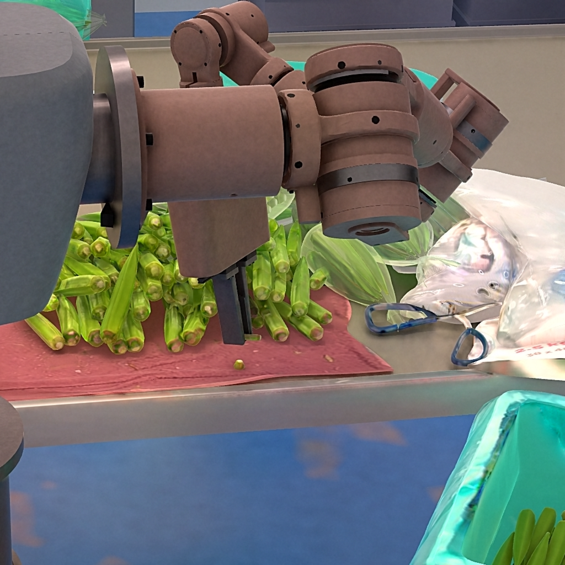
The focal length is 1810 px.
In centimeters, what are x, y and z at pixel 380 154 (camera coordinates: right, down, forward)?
(8.0, -10.5, 148.7)

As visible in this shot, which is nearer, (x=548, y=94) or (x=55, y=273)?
(x=55, y=273)

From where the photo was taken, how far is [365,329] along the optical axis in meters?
2.178

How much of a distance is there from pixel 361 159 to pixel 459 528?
0.506 metres

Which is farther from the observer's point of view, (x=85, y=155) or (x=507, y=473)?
(x=507, y=473)

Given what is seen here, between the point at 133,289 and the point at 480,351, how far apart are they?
41.5 cm

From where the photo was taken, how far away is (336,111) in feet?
4.915

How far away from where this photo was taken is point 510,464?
201.9 cm

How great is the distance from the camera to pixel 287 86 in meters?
1.892

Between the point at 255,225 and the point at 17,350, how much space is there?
1.061 ft

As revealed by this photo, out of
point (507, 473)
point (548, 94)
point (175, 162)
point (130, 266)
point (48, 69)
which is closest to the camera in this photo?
point (48, 69)

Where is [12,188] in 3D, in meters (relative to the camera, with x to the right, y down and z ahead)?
(-0.206, -0.072, 1.384)

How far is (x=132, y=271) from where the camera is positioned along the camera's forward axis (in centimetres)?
214.2

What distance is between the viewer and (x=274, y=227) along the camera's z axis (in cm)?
224.5

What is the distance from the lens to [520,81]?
9.565 feet

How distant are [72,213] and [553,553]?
79.2 centimetres

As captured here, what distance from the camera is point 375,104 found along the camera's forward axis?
1.495 metres
